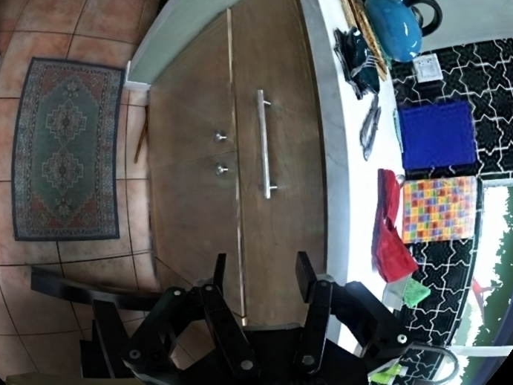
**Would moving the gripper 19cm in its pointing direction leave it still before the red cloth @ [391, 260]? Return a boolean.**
false

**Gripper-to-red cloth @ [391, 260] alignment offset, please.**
25.9cm to the right, then 13.0cm down

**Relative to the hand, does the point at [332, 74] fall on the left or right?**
right

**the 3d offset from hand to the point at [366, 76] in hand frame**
21.4cm to the right, then 20.0cm up, then 23.3cm forward

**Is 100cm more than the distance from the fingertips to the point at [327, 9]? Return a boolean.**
true

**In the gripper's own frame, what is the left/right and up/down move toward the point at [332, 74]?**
11.7cm to the right, then 18.1cm up

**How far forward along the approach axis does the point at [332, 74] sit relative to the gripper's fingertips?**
17.2cm

